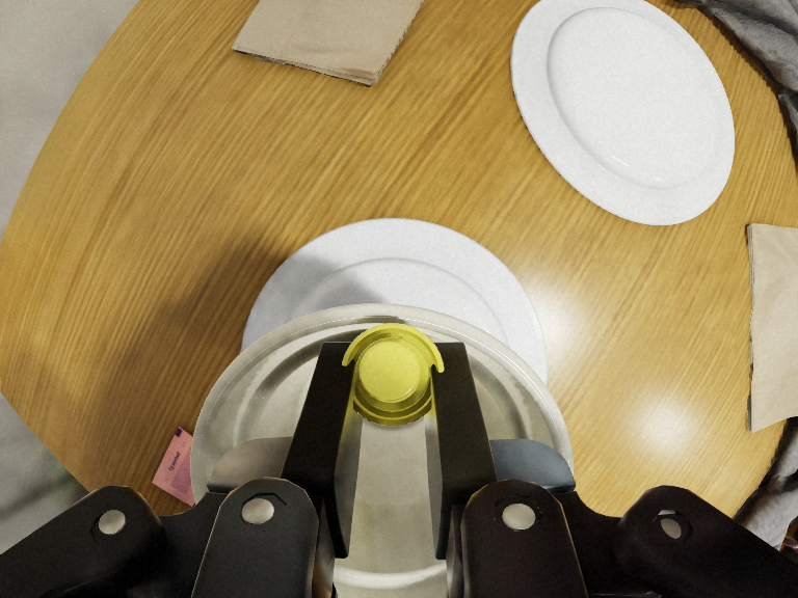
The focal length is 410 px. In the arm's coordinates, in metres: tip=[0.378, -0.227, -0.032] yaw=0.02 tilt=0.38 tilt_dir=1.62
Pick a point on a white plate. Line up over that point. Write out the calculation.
White plate: at (605, 62)
Where the gripper would land: (396, 357)
Error right in the picture ≈ 0.135 m
Error up in the picture ≈ 0.167 m
Picture right, in the arm's axes = (cos(yaw), sin(yaw)) = (cos(0.02), sin(0.02)) = (1.000, 0.020)
Picture up, in the arm's axes = (-sin(yaw), cos(yaw)) = (-0.020, 1.000)
Move = error right × picture right + error up × picture up = 0.135 × (1.000, 0.020) + 0.167 × (-0.020, 1.000) = (0.132, 0.170) m
Goal = tip + move = (0.378, -0.227) + (0.132, 0.170) = (0.510, -0.057) m
Distance to move = √(0.132² + 0.170²) = 0.215 m
Already lined up (within 0.02 m)? 0.215 ≥ 0.02, so no
